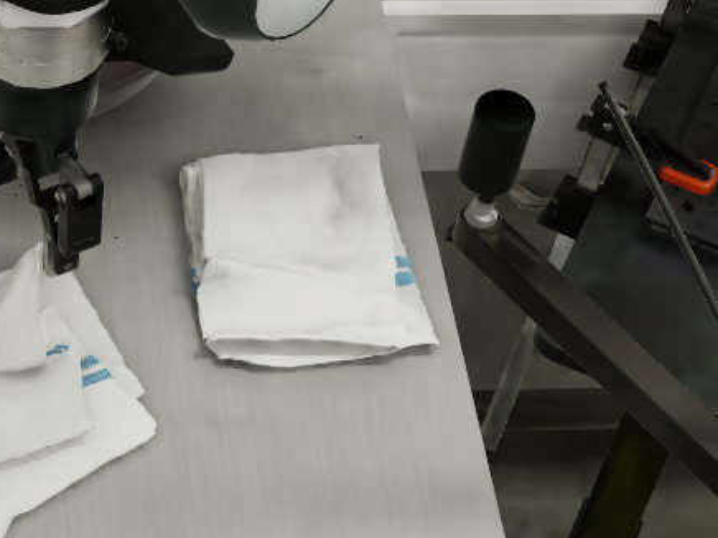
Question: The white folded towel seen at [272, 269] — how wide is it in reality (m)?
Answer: about 0.16 m

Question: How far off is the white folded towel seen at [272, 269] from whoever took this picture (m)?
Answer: about 1.65 m

